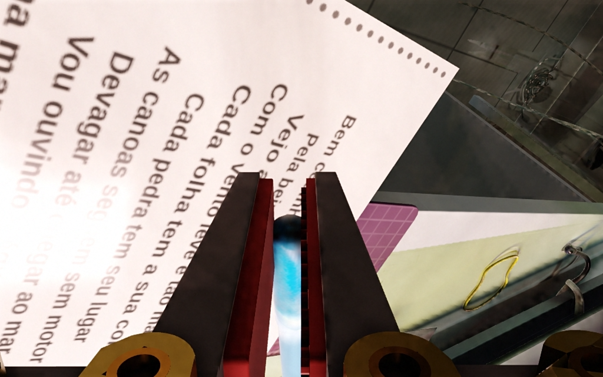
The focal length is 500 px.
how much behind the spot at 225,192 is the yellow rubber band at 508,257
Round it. about 19 cm
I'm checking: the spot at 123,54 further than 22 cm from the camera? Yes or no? no
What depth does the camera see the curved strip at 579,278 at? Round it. about 48 cm
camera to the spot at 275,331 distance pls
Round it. about 28 cm
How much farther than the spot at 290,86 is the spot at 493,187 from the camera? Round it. about 56 cm
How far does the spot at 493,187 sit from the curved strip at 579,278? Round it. about 29 cm
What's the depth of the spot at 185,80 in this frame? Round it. about 16 cm
